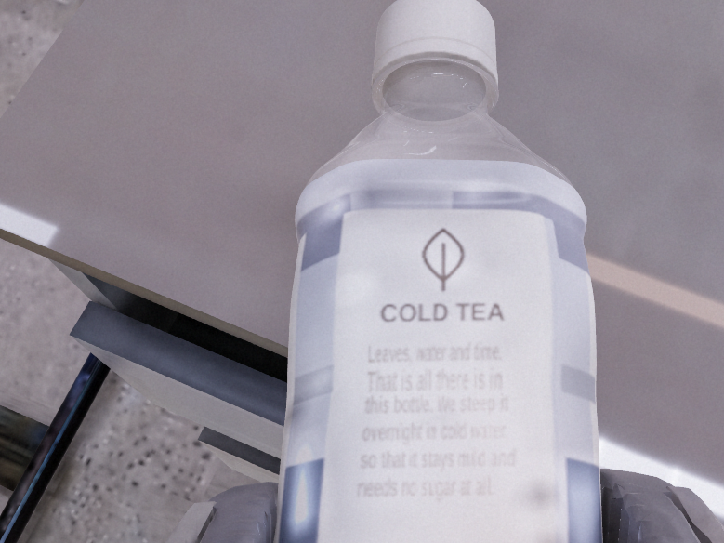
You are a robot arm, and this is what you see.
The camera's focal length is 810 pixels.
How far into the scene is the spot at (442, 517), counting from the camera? 132 millimeters
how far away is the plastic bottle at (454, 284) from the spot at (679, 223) 160 millimeters
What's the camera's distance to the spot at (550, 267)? 153 millimeters
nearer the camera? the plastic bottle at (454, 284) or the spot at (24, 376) the plastic bottle at (454, 284)
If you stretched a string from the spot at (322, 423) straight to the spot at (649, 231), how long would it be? 175 millimeters
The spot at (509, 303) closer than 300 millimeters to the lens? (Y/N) Y
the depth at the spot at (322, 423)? 146 millimeters
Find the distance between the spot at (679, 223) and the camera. 278 millimeters
